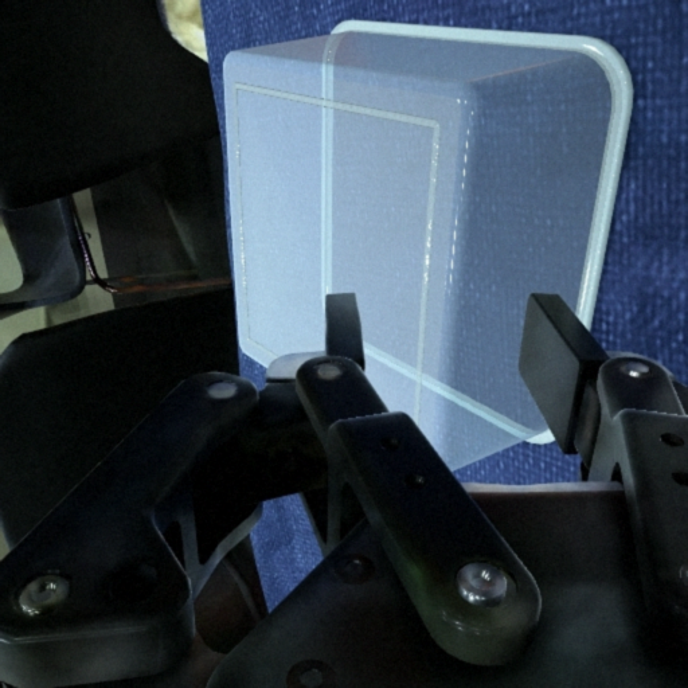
* **larger camera distance pixel (380, 535) or pixel (315, 440):** Pixel (315, 440).
* **pixel (630, 483) camera range:** 10 cm.
* **camera-to-pixel (55, 469) distance:** 85 cm.
* **range pixel (73, 452) to pixel (187, 427):** 81 cm.
* **pixel (26, 235)/pixel (187, 427) farther from lens:** Pixel (26, 235).
